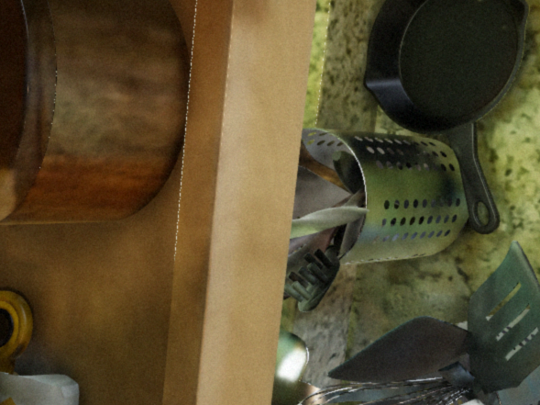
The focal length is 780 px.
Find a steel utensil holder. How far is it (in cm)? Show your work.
Position in the image: (441, 201)
Endpoints: (380, 133), (394, 259)
Size in the image = sqrt((394 - 380)**2 + (259 - 133)**2) = 127 px
Actual size ~ 11.3 cm
Distance from the camera = focal length * actual size / size in the image = 780 * 11.3 / 127 = 69.4 cm
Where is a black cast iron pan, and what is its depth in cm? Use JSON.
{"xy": [442, 12], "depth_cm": 74.2}
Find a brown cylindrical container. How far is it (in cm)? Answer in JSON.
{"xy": [27, 51], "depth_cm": 22.2}
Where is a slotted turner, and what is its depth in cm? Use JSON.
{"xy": [498, 377], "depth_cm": 50.6}
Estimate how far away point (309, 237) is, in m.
0.687
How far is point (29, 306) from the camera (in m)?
0.353
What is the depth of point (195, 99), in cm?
26.2
